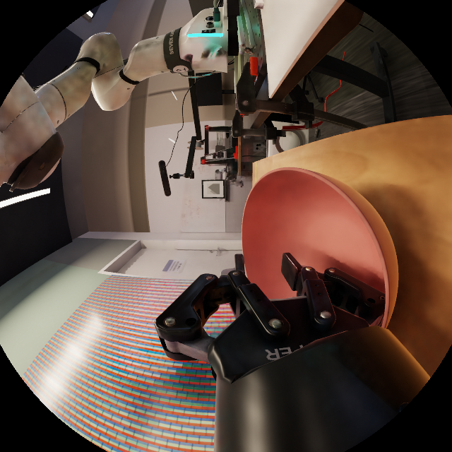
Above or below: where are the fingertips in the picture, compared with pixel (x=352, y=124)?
below

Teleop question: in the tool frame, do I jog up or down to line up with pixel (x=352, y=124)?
up

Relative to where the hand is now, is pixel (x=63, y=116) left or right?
left

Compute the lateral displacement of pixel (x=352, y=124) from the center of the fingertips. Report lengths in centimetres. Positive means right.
18.6

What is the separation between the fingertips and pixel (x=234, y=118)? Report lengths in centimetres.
40.2

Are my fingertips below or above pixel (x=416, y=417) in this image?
above

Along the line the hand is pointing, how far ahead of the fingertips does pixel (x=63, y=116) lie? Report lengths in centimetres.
8.2

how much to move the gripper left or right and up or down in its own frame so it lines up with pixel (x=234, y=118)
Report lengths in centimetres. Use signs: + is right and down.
[-1.6, -25.9]

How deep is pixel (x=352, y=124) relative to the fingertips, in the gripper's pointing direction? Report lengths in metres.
0.099

